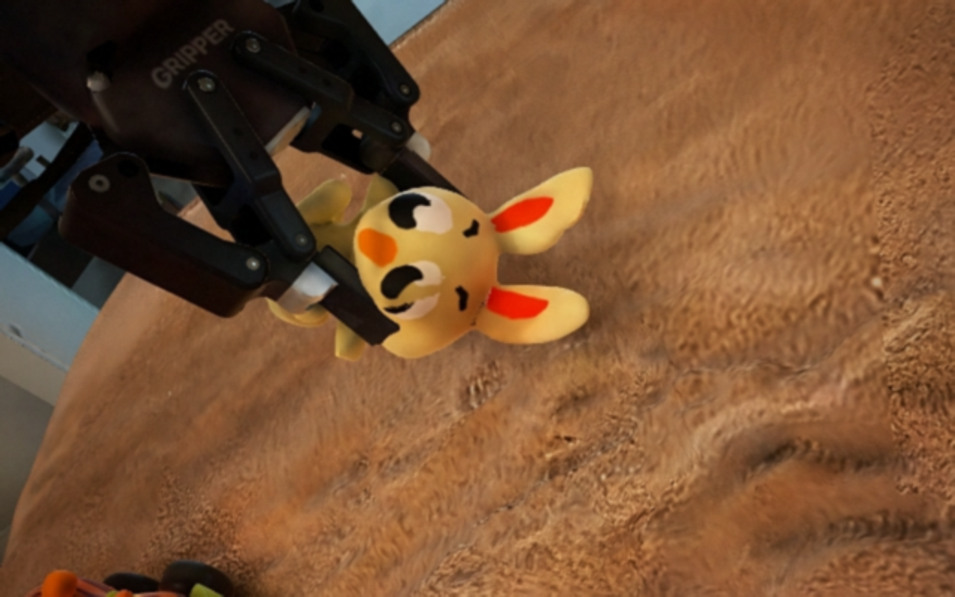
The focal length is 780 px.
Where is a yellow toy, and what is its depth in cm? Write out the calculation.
Location: (402, 235)
Edge pixels: (443, 189), (449, 344)
Size in the image = sqrt((449 - 443)^2 + (344 - 189)^2) = 155 px
True size: about 5.4 cm
Distance = focal length * true size / size in the image = 780 * 5.4 / 155 = 27.2 cm
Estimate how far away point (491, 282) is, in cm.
26.6
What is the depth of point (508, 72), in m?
0.47
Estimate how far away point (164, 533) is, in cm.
38.2
